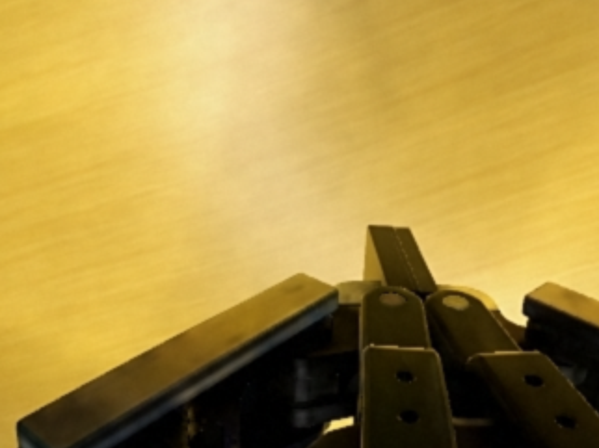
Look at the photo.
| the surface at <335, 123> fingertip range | 9 cm |
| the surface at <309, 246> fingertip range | 10 cm |
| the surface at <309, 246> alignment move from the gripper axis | left 2 cm, down 4 cm |
